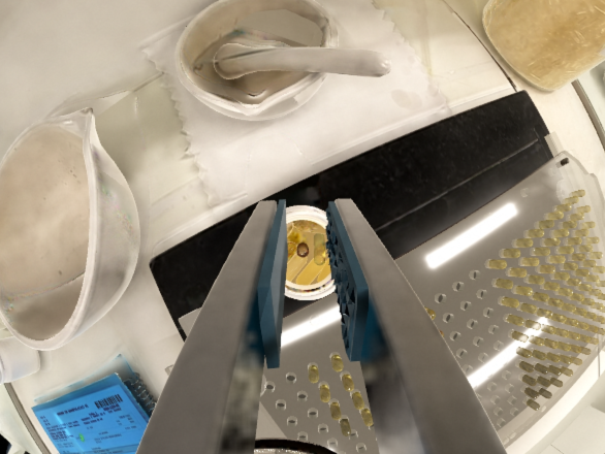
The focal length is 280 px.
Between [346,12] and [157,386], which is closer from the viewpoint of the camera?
[157,386]

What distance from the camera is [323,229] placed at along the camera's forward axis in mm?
149

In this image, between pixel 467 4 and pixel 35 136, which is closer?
pixel 35 136

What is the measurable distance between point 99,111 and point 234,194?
18.9 centimetres

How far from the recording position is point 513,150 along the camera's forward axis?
20.7cm

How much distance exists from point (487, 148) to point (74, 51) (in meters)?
0.36

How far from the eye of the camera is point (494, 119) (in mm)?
209

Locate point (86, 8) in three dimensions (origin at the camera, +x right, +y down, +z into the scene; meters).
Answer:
(-0.160, -0.162, 0.118)

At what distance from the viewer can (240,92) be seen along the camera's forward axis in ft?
0.71

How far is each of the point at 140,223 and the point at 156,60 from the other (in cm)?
15.6

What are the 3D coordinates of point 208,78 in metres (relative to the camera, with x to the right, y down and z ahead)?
(-0.079, -0.123, 0.202)

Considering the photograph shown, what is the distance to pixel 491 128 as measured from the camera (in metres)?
0.21

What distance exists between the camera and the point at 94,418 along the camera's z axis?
189 millimetres

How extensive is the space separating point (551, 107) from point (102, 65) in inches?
19.55

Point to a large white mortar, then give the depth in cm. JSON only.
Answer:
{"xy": [57, 208], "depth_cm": 19.9}

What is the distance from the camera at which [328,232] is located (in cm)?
8.9

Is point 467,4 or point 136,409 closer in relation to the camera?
point 136,409

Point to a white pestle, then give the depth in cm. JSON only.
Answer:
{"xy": [228, 59], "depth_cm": 19.1}

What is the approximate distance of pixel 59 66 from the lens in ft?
0.48
